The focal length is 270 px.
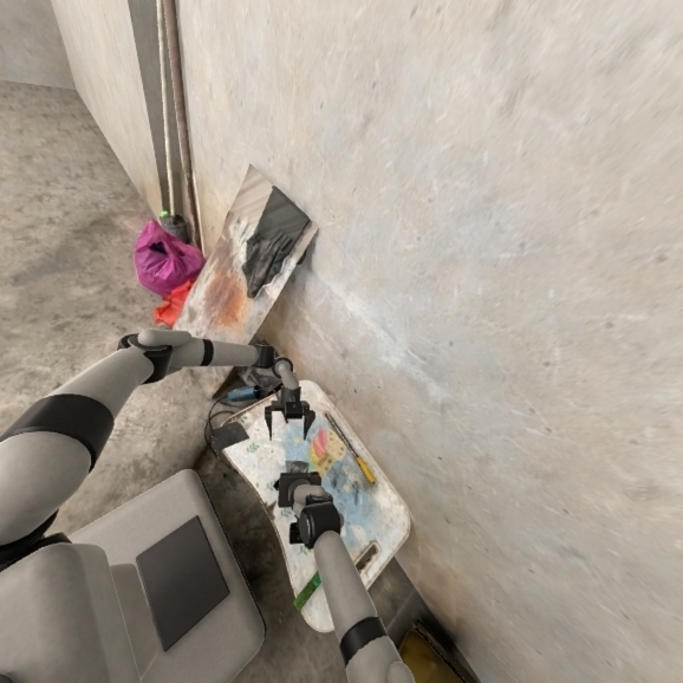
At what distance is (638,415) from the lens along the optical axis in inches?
15.96

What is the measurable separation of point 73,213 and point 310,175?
5.517ft

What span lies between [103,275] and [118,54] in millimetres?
1014

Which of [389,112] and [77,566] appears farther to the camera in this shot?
[389,112]

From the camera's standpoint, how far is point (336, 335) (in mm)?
852

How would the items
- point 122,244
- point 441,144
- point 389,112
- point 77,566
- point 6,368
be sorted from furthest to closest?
point 122,244
point 6,368
point 389,112
point 441,144
point 77,566

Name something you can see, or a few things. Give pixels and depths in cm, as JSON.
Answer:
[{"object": "black cloth", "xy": [277, 239], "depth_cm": 77.4}, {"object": "rusty sheet", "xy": [226, 312], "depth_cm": 96.5}, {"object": "magenta plastic bag", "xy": [156, 268], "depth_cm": 113.5}]

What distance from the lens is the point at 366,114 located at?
0.515m

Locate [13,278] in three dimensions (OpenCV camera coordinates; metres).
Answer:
(-1.500, -0.293, 1.088)

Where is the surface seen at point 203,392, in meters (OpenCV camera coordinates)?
(-0.601, 0.211, 1.104)

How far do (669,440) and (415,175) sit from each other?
0.537 metres

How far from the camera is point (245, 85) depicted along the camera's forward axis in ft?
2.426

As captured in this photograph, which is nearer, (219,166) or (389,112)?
(389,112)

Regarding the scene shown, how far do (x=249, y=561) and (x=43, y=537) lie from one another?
0.748 meters

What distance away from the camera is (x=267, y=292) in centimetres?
86.2

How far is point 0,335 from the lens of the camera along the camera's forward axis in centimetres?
95.1

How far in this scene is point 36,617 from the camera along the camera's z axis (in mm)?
225

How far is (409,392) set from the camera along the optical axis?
709mm
